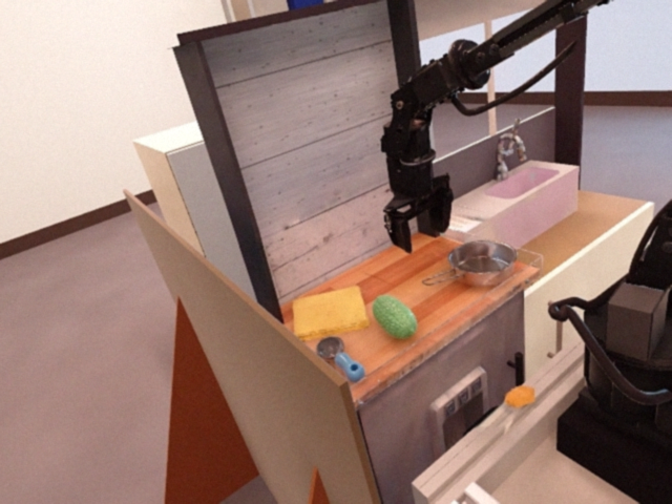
Operator: Is the green bitter gourd at (x=392, y=310) more remote from the camera than the silver metal pot at (x=476, y=271)?
A) Yes B) No
Robot: B
Operator: Work out how far point (x=528, y=33) is from the camera's viewpoint.
A) 0.561 meters B) 0.343 meters
Robot: B
Operator: Distance from the silver metal pot at (x=476, y=271) to the yellow cloth at (x=333, y=309)?
A) 0.995 meters B) 0.226 meters C) 0.474 meters
Robot: B
